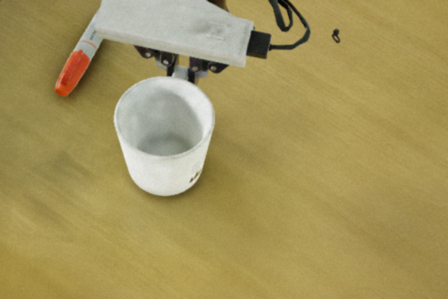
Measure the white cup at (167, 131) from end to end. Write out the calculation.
Actual size ≈ 11.4 cm
Edges: (145, 79), (190, 186)
Size in pixels = √((190 - 145)² + (186 - 79)²) = 116 px
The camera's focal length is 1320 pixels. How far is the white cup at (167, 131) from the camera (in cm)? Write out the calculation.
Depth = focal length × actual size / size in pixels = 1320 × 11.4 / 116 = 129.7 cm
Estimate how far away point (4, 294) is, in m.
1.252
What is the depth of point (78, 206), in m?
1.305
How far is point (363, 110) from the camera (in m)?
1.371
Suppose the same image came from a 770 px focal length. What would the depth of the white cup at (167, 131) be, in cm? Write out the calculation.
Depth = focal length × actual size / size in pixels = 770 × 11.4 / 116 = 75.7 cm
